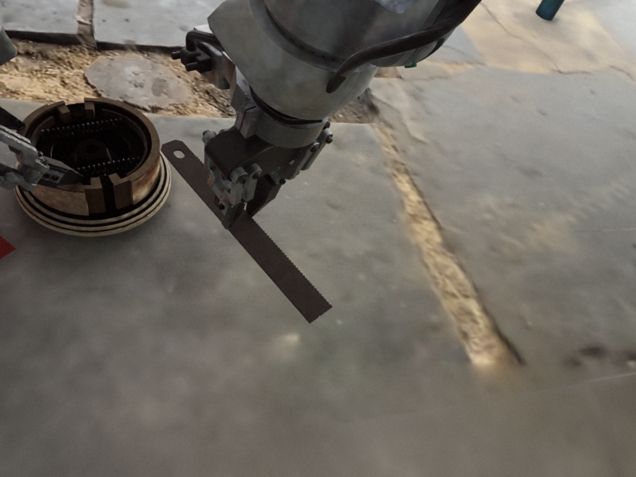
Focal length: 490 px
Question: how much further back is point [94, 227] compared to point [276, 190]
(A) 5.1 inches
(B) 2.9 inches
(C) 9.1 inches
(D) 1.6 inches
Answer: (B)

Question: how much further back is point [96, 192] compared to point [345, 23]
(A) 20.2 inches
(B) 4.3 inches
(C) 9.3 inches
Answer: (C)

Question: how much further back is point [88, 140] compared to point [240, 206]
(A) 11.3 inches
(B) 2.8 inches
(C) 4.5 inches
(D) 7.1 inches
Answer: (C)

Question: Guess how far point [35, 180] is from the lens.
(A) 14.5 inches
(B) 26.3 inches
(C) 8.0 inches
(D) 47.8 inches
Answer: (A)

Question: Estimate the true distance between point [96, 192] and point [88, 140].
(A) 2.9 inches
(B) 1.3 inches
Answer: (A)

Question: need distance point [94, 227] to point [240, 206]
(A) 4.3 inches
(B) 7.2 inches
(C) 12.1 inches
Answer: (B)

